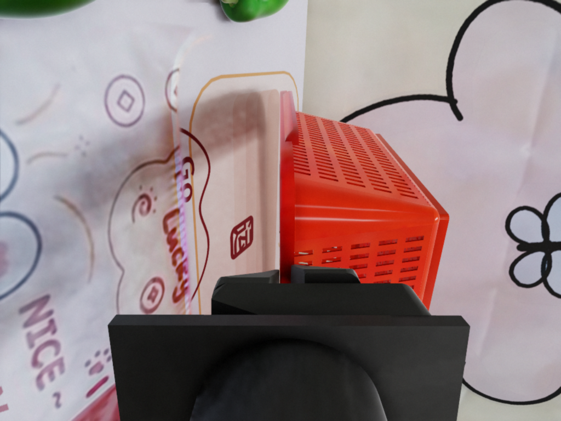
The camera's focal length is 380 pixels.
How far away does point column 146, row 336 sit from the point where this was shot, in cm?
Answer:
about 10.9 cm
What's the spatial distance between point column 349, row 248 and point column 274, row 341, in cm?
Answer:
about 11.9 cm
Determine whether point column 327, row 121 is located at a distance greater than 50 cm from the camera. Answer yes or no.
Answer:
no
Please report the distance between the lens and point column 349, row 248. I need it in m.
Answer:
about 0.218 m
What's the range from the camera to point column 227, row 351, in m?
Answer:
about 0.110 m
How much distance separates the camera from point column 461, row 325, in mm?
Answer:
about 108 mm
